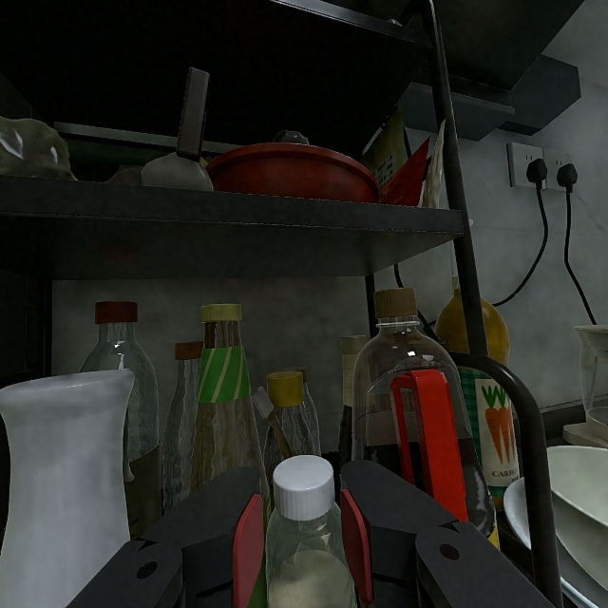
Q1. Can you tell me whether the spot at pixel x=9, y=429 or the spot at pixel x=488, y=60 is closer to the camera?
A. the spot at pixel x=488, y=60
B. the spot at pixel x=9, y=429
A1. B. the spot at pixel x=9, y=429

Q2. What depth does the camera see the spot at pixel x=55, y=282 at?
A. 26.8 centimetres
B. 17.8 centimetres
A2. A. 26.8 centimetres

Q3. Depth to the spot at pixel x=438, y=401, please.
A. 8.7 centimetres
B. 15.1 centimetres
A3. B. 15.1 centimetres

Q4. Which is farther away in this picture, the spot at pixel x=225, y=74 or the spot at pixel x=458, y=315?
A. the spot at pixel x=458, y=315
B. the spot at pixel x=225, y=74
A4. A. the spot at pixel x=458, y=315

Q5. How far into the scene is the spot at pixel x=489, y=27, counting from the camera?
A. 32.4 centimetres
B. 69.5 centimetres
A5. A. 32.4 centimetres

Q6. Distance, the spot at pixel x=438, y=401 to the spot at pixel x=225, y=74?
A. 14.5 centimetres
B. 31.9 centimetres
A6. B. 31.9 centimetres

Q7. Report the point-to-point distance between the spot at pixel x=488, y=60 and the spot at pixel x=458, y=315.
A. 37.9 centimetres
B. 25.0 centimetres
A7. A. 37.9 centimetres

